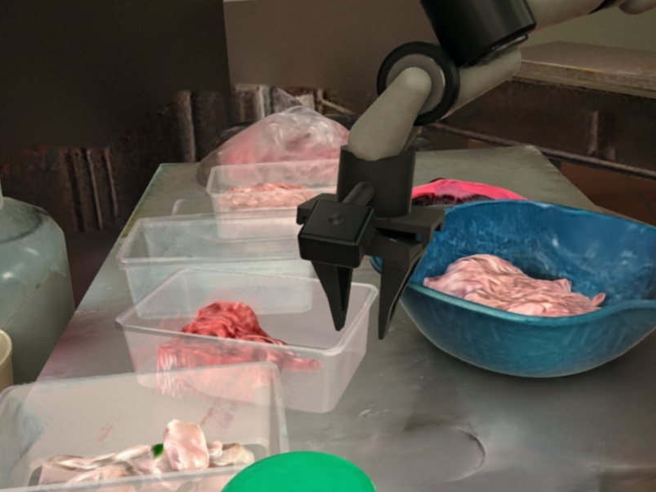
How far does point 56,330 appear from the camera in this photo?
1899 mm

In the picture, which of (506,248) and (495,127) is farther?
(495,127)

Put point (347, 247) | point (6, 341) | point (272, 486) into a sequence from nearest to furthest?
point (272, 486) < point (347, 247) < point (6, 341)

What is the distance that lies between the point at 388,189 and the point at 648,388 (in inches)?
10.36

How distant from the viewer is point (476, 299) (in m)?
0.727

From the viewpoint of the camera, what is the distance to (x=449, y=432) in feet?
1.988

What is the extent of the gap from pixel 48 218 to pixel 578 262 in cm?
143.2

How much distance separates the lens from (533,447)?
585mm

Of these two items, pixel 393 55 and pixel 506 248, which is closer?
pixel 393 55

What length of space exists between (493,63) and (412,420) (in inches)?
10.50

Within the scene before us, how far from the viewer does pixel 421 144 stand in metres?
1.620

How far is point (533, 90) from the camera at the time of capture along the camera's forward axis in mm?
2064

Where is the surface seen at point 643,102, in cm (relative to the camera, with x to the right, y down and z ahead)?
(69.7, -31.7, 183.4)

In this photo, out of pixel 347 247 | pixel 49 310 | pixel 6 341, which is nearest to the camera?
pixel 347 247

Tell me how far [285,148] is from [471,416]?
0.597 m

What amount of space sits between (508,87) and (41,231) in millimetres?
1205

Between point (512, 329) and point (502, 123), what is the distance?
1.636 m

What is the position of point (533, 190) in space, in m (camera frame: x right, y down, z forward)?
(0.278, -0.075, 1.119)

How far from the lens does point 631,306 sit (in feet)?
2.006

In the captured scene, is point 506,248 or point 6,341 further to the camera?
point 6,341

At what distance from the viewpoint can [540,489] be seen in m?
0.543

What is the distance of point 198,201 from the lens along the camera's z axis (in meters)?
1.132

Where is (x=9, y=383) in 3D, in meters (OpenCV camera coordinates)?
(-0.617, 0.266, 1.585)
